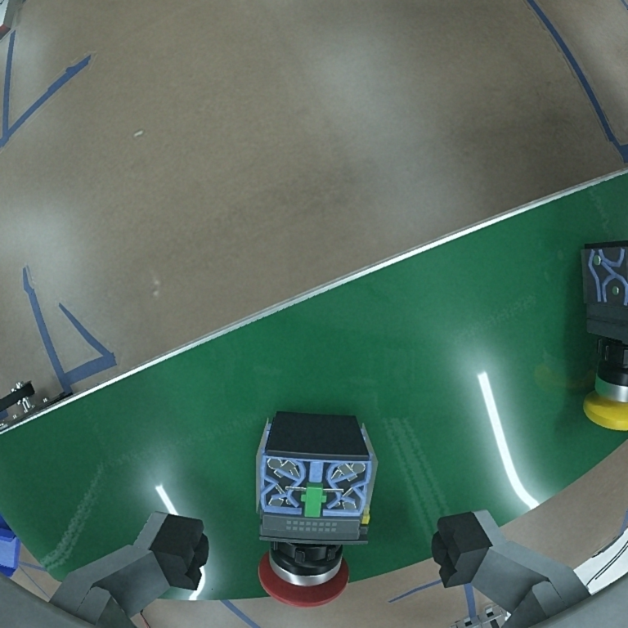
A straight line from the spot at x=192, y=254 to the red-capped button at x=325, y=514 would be 6.1 in long.
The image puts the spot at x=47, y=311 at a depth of 7.3 in.
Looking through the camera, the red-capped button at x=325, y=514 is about 3.4 in away.
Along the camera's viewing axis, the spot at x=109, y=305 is 7.2 in out.
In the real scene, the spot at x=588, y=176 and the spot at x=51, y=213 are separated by 16.0 in, point to point.
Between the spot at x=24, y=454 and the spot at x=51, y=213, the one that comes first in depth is the spot at x=24, y=454.
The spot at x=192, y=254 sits 7.0 in from the camera.
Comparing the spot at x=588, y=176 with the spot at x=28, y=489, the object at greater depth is the spot at x=588, y=176.
